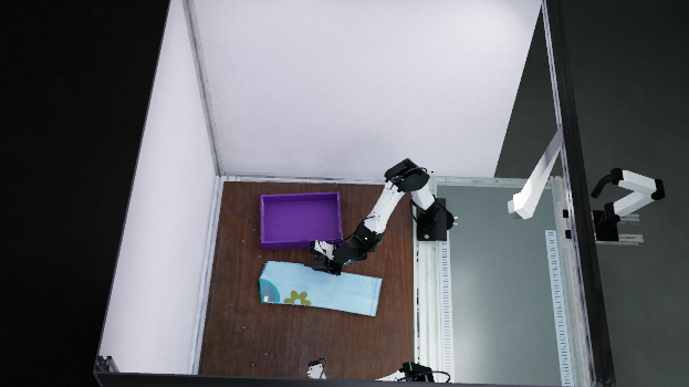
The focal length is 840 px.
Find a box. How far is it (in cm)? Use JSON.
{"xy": [316, 222], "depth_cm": 303.3}
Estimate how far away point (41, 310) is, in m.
3.684
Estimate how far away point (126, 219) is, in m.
1.932
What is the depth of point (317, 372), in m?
2.388
